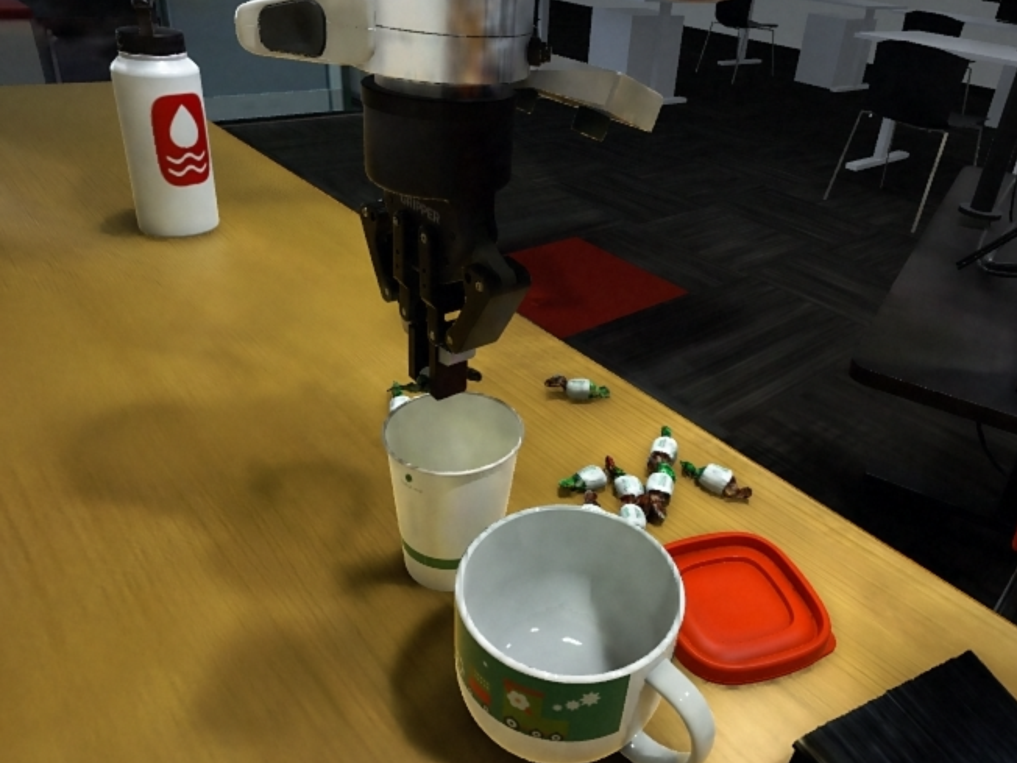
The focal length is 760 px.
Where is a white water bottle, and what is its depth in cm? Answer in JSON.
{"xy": [184, 184], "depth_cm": 91.6}
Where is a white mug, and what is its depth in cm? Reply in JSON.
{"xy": [524, 593], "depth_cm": 46.4}
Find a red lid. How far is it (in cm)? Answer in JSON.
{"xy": [724, 581], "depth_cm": 52.0}
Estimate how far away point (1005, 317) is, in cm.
85.5
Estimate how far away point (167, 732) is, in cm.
39.3
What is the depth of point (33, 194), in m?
1.019
